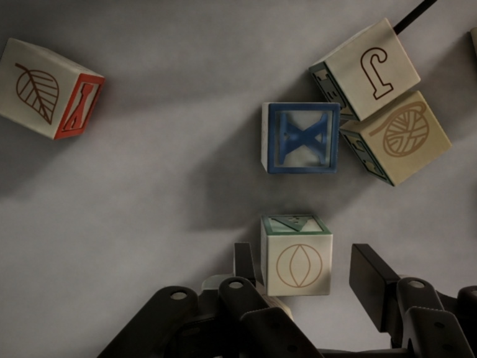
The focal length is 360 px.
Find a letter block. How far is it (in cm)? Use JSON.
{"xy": [317, 127], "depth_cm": 15.1}
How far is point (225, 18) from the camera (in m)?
0.170
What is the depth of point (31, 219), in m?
0.186
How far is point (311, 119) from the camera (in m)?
0.151
